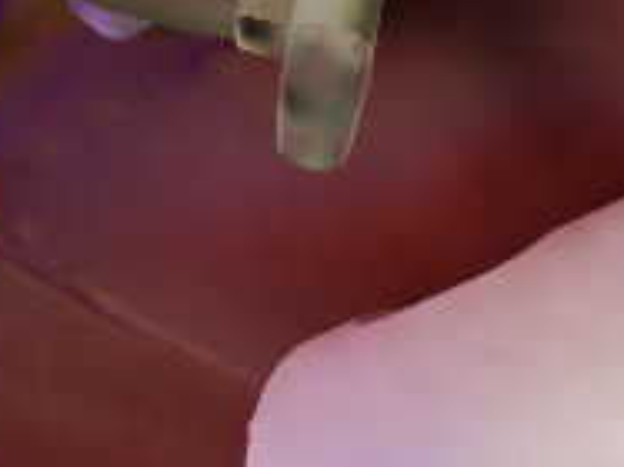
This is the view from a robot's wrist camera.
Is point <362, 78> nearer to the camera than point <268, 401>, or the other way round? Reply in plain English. Looks like point <362, 78>.
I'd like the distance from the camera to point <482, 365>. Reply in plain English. 0.053 m from the camera.
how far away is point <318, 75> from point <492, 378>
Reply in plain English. Looks like 0.022 m.
